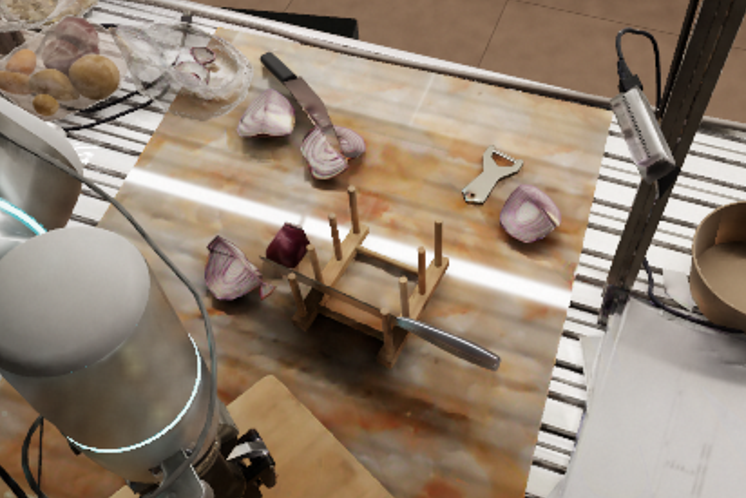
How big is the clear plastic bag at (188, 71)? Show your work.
True size: about 20.3 cm
Opposite edges: (110, 35), (244, 98)
Size in the image = sqrt((244 - 110)^2 + (98 - 35)^2) = 148 px
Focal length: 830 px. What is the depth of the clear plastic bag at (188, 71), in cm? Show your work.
Distance = focal length * true size / size in the image = 830 * 20.3 / 148 = 113.8 cm
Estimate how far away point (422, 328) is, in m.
0.864
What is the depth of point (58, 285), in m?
0.447
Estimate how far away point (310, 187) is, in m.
1.090
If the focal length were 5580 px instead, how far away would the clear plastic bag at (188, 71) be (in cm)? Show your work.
Distance = focal length * true size / size in the image = 5580 * 20.3 / 148 = 765.4 cm
